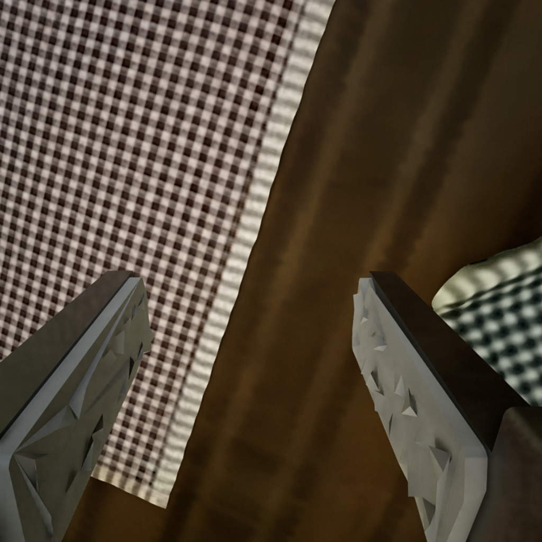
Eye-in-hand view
- viewer distance to the spot at pixel <300, 337>: 23 cm.
- distance camera to the spot at pixel <68, 52>: 23 cm.
- d(the spot at pixel <414, 255>, the spot at pixel <300, 337>): 8 cm.
- the spot at pixel <163, 535>–the spot at pixel <162, 207> distance: 22 cm.
- foreground pick, the spot at pixel <503, 364> vs the spot at pixel <162, 207>: The spot at pixel <503, 364>.
- which nearer the spot at pixel <163, 535> vs the spot at pixel <414, 255>: The spot at pixel <414, 255>.
- sensor-to-spot at pixel <169, 166> distance: 22 cm.
